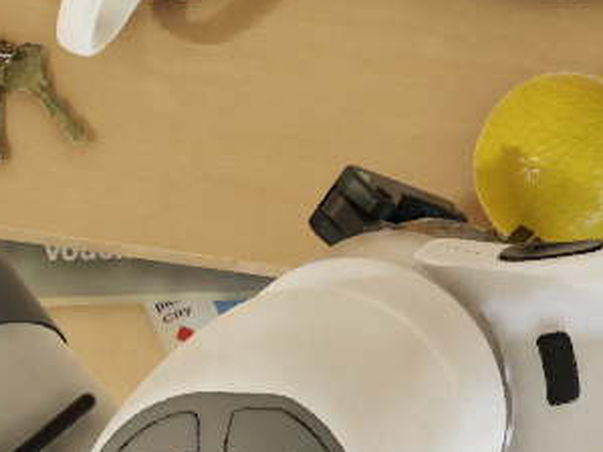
Question: How far away from the viewer does the yellow fruit at <571, 160> sit? Reply in plain English.
Answer: Close to 90.7cm.

Question: What's the camera's distance to the spot at pixel <565, 128>? Reply in plain English.
Answer: The spot at pixel <565, 128> sits about 91.0cm away.

Question: the depth at the spot at pixel <301, 249>? Reply in plain English.
Answer: About 97.0cm.

